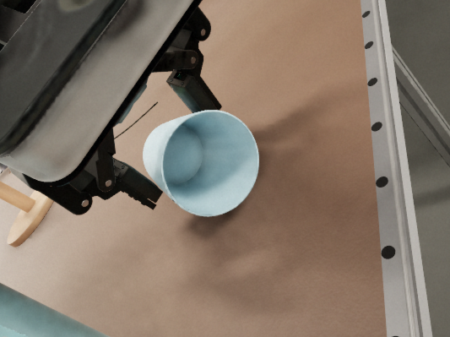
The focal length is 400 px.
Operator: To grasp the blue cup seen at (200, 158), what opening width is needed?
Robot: around 7.2 centimetres
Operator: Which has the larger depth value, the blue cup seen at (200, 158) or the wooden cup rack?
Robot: the wooden cup rack
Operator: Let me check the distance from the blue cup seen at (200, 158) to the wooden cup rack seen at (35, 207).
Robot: around 46.2 centimetres
